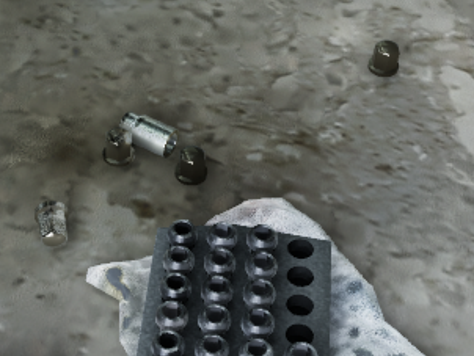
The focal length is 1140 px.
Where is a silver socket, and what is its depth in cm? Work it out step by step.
Pixel: (156, 130)
Edge pixels: (121, 120), (176, 145)
Size in pixels = sqrt((176 - 121)^2 + (145 - 120)^2) = 60 px
Real size: about 4.7 cm
Distance = focal length * real size / size in pixels = 1140 * 4.7 / 60 = 89.3 cm
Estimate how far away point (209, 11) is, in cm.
101.2
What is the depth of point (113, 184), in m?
0.875
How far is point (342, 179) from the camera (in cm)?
87.4
